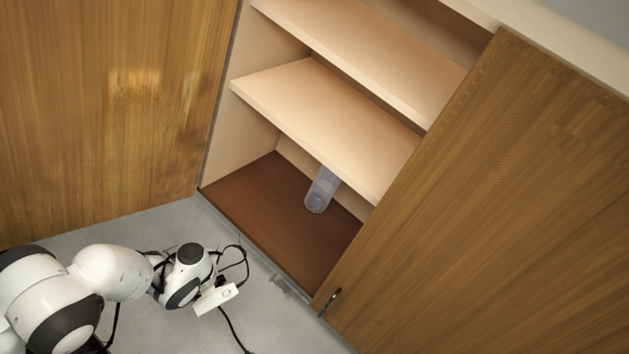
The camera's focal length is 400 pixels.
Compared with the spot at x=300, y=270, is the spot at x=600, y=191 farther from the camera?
nope

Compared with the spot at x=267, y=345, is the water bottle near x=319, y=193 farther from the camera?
nope

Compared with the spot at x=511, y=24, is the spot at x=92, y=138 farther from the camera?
yep

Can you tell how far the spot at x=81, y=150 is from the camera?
approximately 783 millimetres

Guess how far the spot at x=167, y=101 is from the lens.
approximately 824 millimetres

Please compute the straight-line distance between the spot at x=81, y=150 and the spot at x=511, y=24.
approximately 781 millimetres

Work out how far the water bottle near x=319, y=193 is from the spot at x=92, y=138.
approximately 595 millimetres

